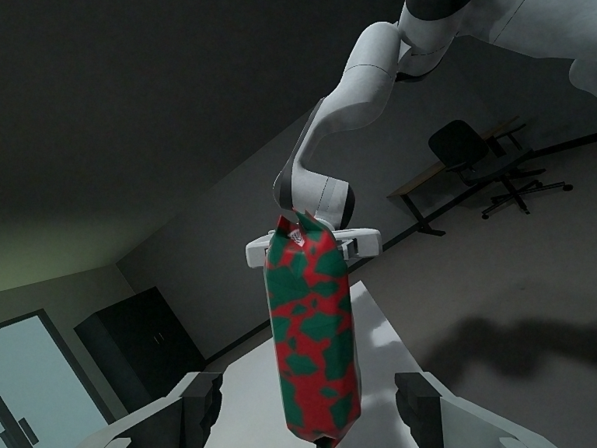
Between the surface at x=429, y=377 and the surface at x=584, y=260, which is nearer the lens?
the surface at x=429, y=377
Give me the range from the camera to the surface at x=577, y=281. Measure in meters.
1.054 m
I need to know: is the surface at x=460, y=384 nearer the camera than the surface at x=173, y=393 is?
no
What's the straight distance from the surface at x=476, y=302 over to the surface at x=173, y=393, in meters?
1.843 m
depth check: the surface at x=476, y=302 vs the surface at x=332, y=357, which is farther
the surface at x=476, y=302
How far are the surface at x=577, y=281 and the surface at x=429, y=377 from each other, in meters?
1.775 m
